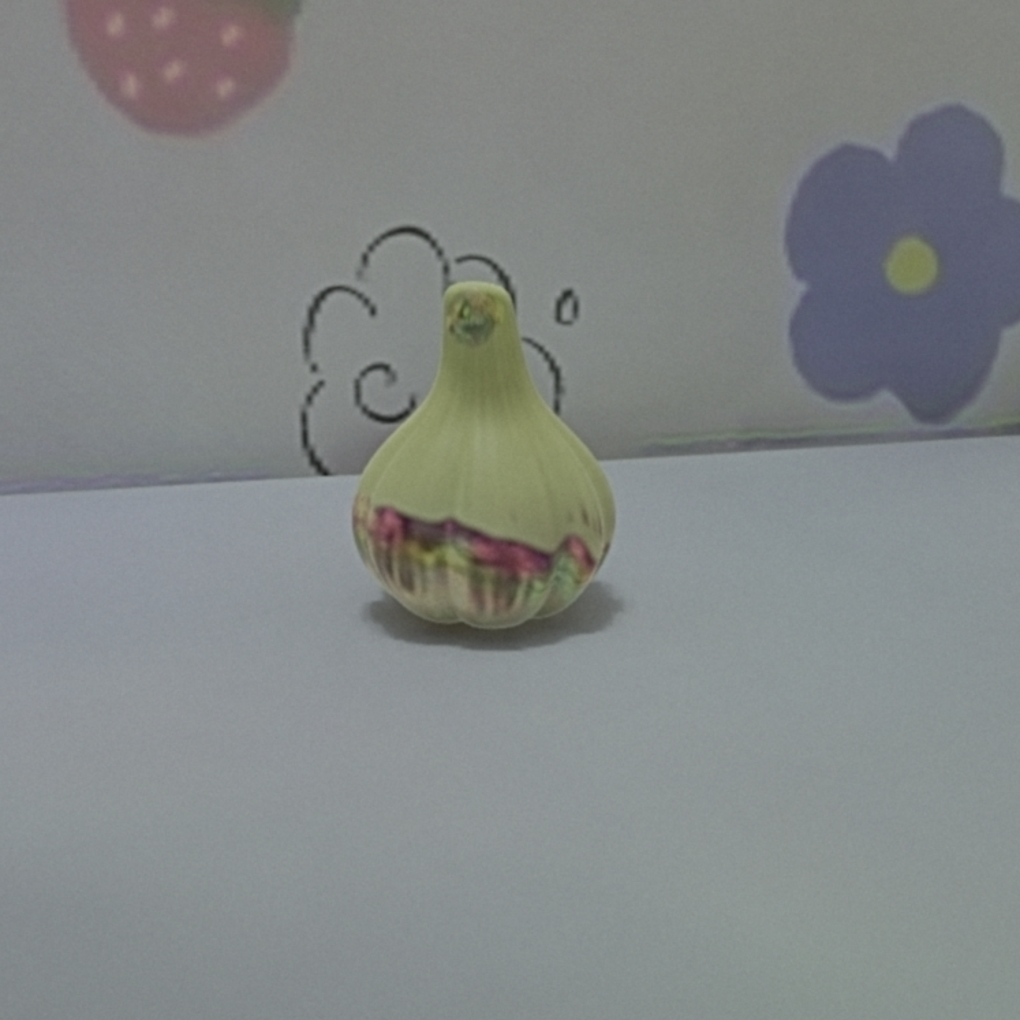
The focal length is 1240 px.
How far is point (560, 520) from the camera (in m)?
0.278
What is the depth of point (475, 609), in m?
0.278
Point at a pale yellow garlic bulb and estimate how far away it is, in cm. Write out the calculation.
Location: (504, 530)
Endpoints: (401, 424), (615, 523)
Apparent span = √((615 − 401)² + (523 − 424)²) = 236 px
Physical span ≈ 5.5 cm
Distance from the camera = focal length × physical span / apparent span = 1240 × 5.5 / 236 = 28.9 cm
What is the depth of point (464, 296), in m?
0.269
